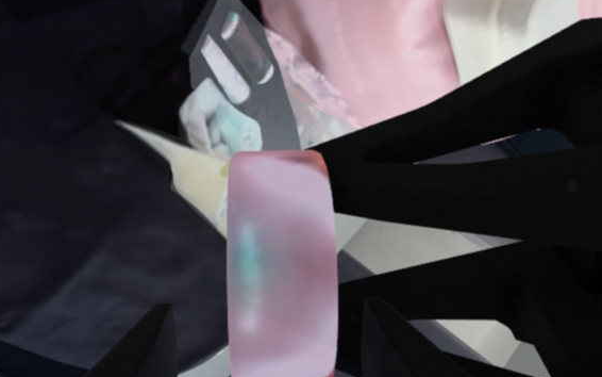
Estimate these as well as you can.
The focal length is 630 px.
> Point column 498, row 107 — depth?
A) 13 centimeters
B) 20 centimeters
A
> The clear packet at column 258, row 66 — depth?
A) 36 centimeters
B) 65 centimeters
A
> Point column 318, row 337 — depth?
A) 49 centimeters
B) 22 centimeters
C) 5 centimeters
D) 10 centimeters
D
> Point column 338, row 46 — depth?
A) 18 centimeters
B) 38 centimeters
B
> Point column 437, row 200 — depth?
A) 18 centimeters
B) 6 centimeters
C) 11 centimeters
C
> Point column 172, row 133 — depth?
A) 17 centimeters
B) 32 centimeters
B
